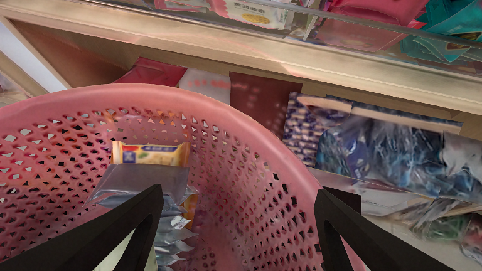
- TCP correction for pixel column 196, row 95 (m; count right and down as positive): [-0.05, -0.01]
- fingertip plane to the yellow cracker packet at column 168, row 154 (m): 0.12
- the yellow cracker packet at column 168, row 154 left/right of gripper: left
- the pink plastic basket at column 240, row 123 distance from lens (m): 0.21
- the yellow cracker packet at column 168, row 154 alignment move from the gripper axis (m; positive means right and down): [-0.08, 0.05]
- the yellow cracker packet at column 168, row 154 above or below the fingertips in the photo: above
